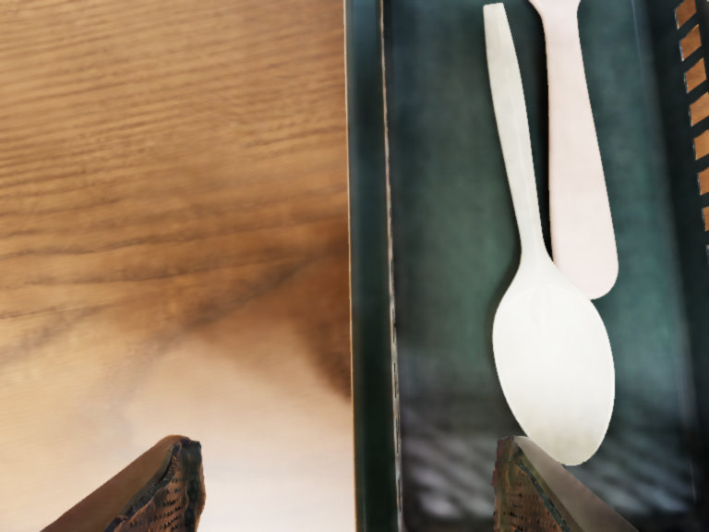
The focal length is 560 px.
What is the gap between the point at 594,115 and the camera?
0.211 m

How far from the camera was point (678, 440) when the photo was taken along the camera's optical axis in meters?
0.191

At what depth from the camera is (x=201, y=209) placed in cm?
20.7

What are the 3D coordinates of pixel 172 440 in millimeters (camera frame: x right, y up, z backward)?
(-29, -28, -91)

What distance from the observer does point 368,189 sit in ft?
0.385

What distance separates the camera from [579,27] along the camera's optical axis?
0.217 meters

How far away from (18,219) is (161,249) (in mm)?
54

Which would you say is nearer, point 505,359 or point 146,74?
point 505,359

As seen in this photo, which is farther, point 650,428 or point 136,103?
point 136,103

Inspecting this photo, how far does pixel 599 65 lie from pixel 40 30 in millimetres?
216

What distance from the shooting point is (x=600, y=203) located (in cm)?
19.5

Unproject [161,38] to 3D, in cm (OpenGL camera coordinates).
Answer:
(-7.5, 8.8, -21.8)

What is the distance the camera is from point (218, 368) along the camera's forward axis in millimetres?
197

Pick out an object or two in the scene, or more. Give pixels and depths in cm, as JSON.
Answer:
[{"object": "white spoon", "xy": [572, 411], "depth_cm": 18.2}]

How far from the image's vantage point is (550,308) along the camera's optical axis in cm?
19.2

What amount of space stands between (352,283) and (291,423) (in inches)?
3.78

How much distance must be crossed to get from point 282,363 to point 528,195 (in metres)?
0.103
